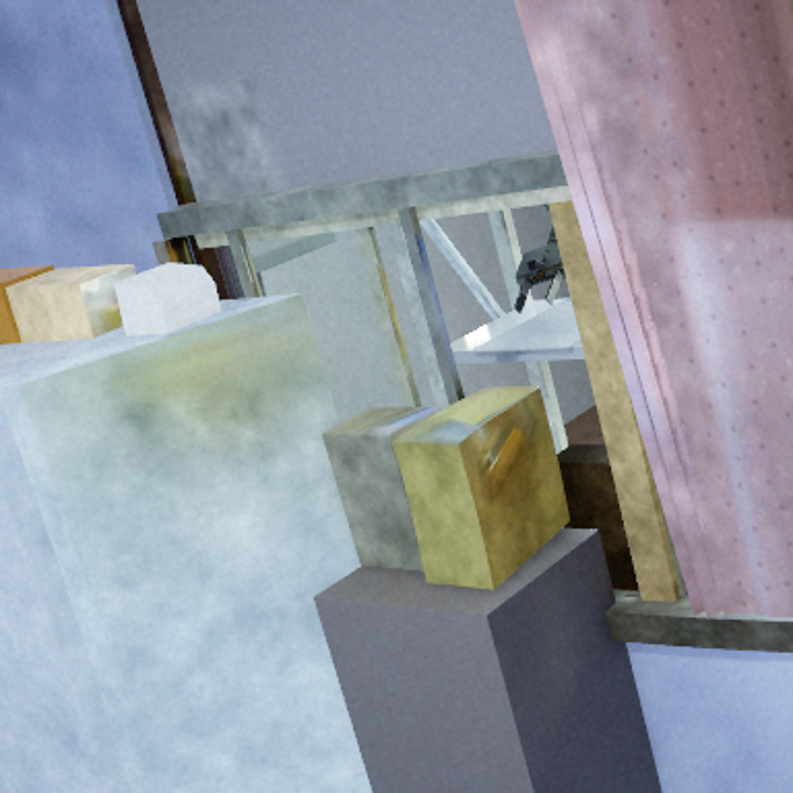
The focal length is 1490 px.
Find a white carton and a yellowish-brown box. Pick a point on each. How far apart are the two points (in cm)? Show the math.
White carton: pixel (160, 298), depth ≈ 306.9 cm
Yellowish-brown box: pixel (469, 453), depth ≈ 293.3 cm
Gap across the image ≈ 71.6 cm
Depth gap = 306.9 - 293.3 = 13.6 cm
Straight-line distance = √(gap across the image² + depth gap²) = √(71.6² + 13.6²) = 72.9 cm
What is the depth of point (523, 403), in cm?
311.9
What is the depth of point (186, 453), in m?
3.100
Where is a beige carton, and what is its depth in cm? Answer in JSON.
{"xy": [87, 296], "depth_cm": 322.5}
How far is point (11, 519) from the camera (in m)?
3.022
